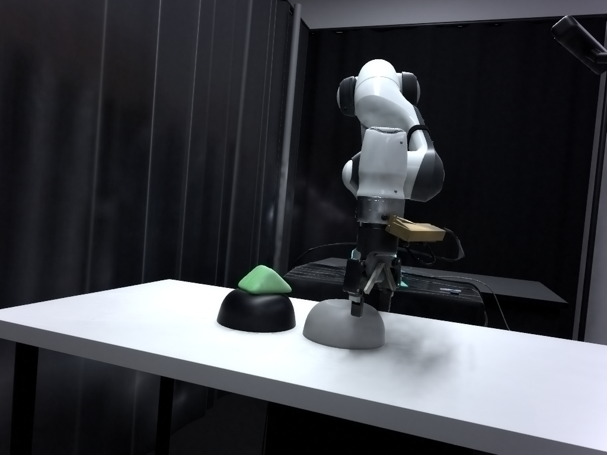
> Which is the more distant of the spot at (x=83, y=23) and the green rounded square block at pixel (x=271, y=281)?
spot at (x=83, y=23)
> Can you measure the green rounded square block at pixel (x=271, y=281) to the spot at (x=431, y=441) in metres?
0.67
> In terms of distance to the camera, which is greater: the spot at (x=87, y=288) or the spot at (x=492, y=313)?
spot at (x=492, y=313)
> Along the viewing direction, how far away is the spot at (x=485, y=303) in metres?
1.99
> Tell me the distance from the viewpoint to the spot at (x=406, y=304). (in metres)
1.23
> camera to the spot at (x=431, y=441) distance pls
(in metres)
1.22
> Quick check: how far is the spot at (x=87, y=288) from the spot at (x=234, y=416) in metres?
1.08
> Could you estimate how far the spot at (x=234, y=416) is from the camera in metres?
2.14
